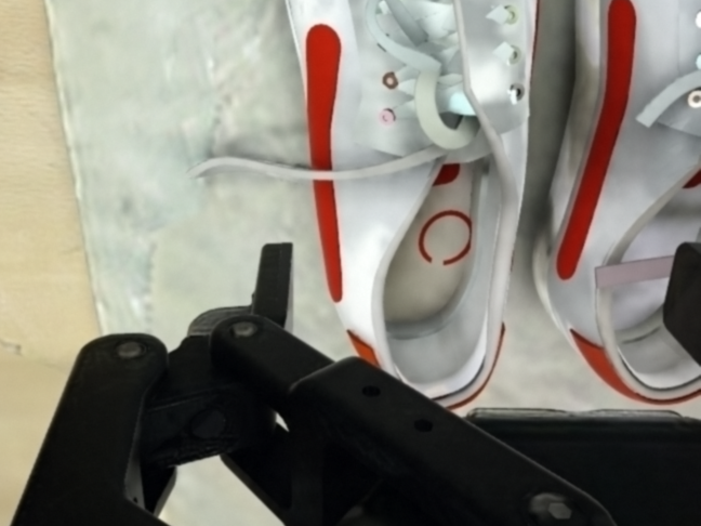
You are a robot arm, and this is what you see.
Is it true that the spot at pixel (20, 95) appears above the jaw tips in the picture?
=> yes
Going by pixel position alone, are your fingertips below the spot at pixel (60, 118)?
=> yes
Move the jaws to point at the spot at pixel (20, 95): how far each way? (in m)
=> 0.158 left; 0.013 up
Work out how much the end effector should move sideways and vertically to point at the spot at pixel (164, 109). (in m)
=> 0.099 left; 0.008 up
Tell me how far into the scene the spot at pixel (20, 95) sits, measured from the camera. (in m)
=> 0.277
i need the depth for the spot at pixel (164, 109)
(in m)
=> 0.275
